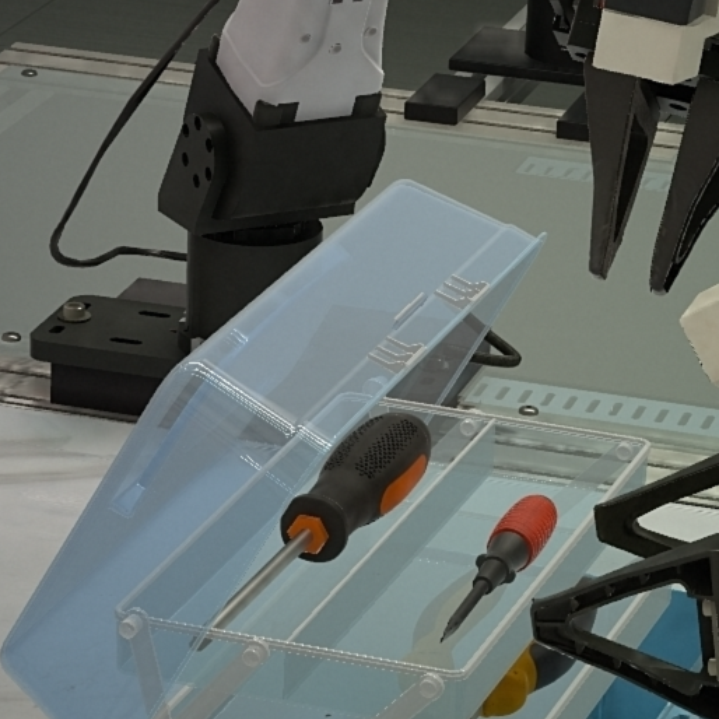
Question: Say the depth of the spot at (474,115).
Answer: The spot at (474,115) lies at roughly 7.9 feet from the camera.

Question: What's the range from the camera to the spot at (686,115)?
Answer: As far as I can tell, the spot at (686,115) is 5.0 feet from the camera.

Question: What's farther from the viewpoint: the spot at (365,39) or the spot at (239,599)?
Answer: Comparing the spot at (365,39) with the spot at (239,599), the object at greater depth is the spot at (365,39).

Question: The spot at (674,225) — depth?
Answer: Along the camera's viewing axis, the spot at (674,225) is 4.8 feet out.

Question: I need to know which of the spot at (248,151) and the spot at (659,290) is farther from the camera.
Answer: Of the spot at (248,151) and the spot at (659,290), the camera is farther from the spot at (248,151).

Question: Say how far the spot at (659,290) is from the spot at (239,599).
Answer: The estimated distance from the spot at (239,599) to the spot at (659,290) is 0.6 feet.

